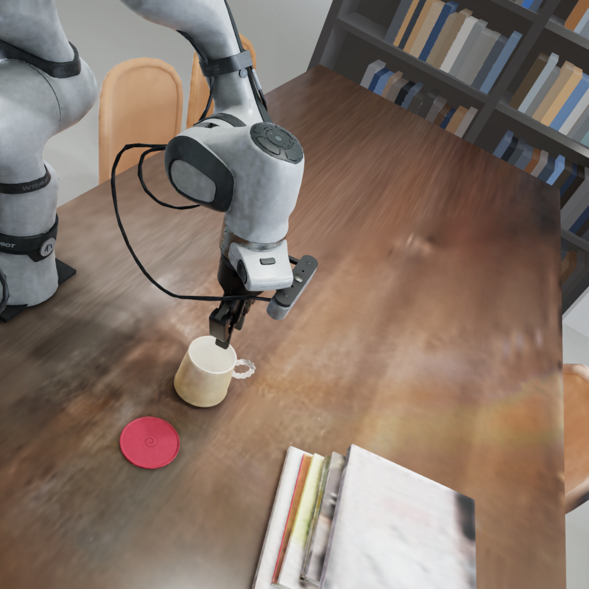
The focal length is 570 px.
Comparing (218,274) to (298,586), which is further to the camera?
(218,274)

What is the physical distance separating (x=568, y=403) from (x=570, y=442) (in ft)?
0.353

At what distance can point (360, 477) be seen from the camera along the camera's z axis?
84.2 cm

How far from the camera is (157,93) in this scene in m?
1.872

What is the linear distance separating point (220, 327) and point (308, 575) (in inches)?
13.67

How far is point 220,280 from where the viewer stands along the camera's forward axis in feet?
2.673

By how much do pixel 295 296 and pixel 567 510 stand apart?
755mm

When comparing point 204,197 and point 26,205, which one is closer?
point 204,197

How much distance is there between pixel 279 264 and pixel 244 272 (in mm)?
49

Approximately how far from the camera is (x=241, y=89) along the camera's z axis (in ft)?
2.485

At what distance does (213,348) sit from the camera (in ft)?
3.123

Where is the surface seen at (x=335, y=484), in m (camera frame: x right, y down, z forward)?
(0.060, 0.281, 0.838)

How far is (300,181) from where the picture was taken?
70.6 centimetres

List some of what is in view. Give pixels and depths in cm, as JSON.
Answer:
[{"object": "beige cup", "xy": [199, 367], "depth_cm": 87.5}, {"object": "red book", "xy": [282, 548], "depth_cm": 77.6}, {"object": "red round coaster", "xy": [158, 444], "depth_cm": 85.0}, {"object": "thin book", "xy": [292, 571], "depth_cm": 74.6}]

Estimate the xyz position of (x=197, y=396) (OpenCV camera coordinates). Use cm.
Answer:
(-15.5, 16.4, 90.7)

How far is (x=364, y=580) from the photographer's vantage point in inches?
28.62

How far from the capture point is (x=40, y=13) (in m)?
0.694

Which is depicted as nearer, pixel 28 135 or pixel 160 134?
pixel 28 135
